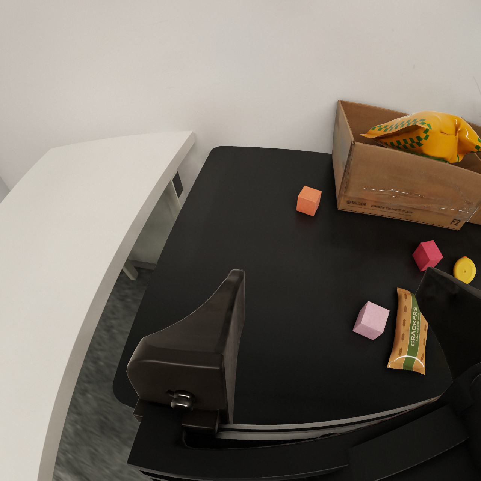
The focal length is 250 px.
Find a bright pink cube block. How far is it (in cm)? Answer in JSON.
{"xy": [430, 257], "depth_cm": 31.7}
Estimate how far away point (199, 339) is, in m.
0.055
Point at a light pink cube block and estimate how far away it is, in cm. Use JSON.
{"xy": [368, 315], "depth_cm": 27.7}
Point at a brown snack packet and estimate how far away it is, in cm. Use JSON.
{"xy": [410, 351], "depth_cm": 25.0}
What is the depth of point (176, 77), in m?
0.475
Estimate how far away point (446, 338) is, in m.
0.084
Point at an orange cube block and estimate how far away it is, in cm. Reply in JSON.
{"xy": [307, 198], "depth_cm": 41.3}
